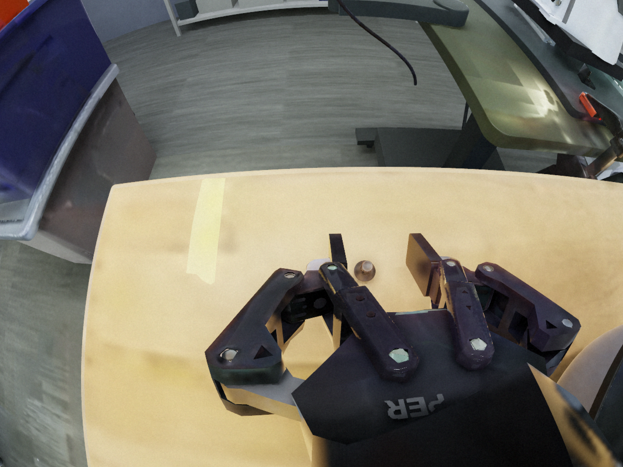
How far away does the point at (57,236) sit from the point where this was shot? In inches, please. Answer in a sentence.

By my estimate, the point at (57,236) is 24.4 inches from the camera.

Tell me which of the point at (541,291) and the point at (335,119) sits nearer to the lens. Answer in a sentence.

Of the point at (541,291) and the point at (335,119), the lower depth value goes to the point at (541,291).

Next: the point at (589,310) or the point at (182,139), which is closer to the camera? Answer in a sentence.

Of the point at (182,139) and the point at (589,310), the one nearer the lens is the point at (589,310).

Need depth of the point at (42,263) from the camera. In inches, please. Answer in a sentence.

The point at (42,263) appears at a camera distance of 39.6 inches.

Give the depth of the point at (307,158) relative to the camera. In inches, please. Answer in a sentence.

The camera sees the point at (307,158) at a depth of 44.5 inches.

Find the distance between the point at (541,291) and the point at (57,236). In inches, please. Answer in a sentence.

The direct distance between the point at (541,291) and the point at (57,236) works out to 41.1 inches.

